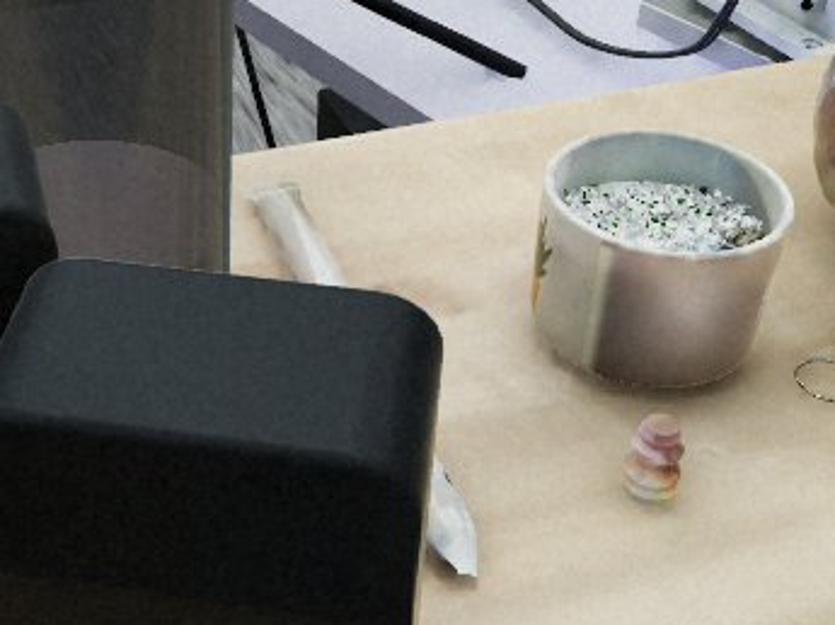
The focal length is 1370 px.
> Planning a pinch grasp: is the white pot narrower than the 6cm finger gap?
A. Yes
B. No
B. No
> Compute the norm of the vector from the white pot located at column 659, row 262 to the long wrapped straw located at column 291, row 226.
A. 8.6cm
B. 14.4cm
C. 24.4cm
D. 5.1cm
B. 14.4cm
> How far does the small stacked ornament lie from the point of view of this shot?
A. 81.1cm
B. 57.3cm
C. 28.6cm
D. 40.5cm
D. 40.5cm
> What's the depth of the long wrapped straw located at column 291, row 226 in this frame?
A. 95.7cm
B. 26.9cm
C. 50.8cm
D. 180.3cm
C. 50.8cm
